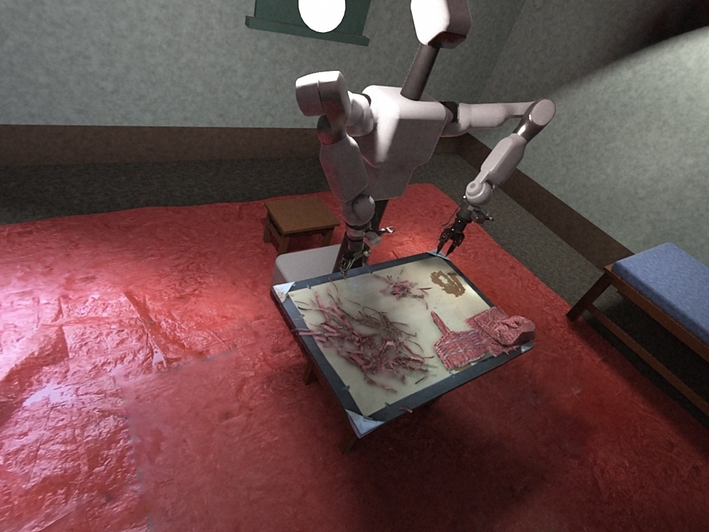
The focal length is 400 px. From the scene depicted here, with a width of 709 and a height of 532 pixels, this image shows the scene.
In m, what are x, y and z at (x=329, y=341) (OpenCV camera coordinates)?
(-0.084, 0.253, 1.348)

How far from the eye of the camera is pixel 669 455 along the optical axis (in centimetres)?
209.5

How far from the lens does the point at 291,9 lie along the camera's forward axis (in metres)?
2.48

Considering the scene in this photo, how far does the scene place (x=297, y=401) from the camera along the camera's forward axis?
5.699 feet

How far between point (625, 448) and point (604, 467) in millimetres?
225

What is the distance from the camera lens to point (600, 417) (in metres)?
2.16

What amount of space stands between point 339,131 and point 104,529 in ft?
4.53

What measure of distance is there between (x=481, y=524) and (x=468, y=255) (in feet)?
5.84

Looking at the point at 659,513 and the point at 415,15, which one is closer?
the point at 415,15

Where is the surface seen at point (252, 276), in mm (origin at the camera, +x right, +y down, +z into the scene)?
(-556, 59, 2191)

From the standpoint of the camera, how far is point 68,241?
201.8 centimetres

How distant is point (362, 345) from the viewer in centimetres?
136.1

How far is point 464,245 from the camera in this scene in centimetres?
302.8

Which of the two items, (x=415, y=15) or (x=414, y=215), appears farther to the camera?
(x=414, y=215)

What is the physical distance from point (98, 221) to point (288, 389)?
1399 mm

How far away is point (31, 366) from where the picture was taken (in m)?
1.52
